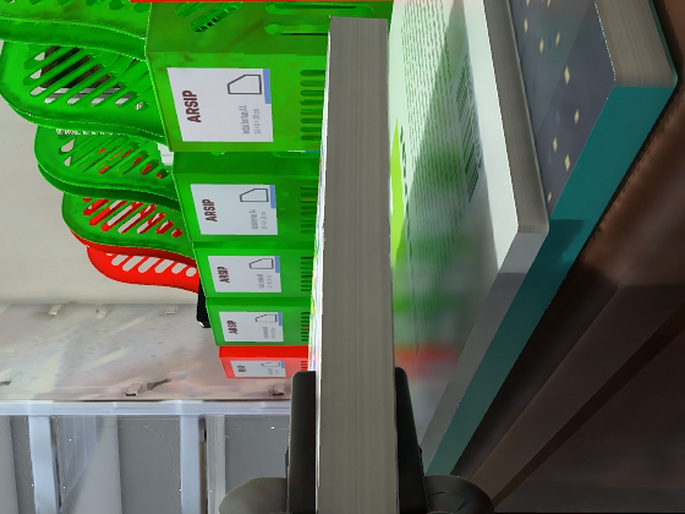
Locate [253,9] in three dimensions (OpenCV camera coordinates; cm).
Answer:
(-4.6, -12.8, 39.8)

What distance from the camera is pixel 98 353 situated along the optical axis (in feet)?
3.270

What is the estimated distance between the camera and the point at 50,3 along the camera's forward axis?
0.503 metres

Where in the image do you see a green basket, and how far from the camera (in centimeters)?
[75, 192], 67.0 centimeters

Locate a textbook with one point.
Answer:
[604,32]

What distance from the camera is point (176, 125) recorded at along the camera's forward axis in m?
0.429

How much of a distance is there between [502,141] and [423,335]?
96mm

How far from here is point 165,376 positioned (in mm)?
935

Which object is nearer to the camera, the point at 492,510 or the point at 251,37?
the point at 492,510

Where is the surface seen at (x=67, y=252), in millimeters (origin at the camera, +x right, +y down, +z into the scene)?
(-378, -6, 1046)

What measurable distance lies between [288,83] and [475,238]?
266 millimetres

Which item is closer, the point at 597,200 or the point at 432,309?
the point at 597,200

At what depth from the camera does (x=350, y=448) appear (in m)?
0.125

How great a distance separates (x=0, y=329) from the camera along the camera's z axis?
1.065 meters

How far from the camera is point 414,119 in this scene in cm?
24.5

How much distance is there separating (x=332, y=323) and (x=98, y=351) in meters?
0.928

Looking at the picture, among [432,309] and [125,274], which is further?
[125,274]

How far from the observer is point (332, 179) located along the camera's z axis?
0.495 ft

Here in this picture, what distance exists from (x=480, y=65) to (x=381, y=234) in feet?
0.130
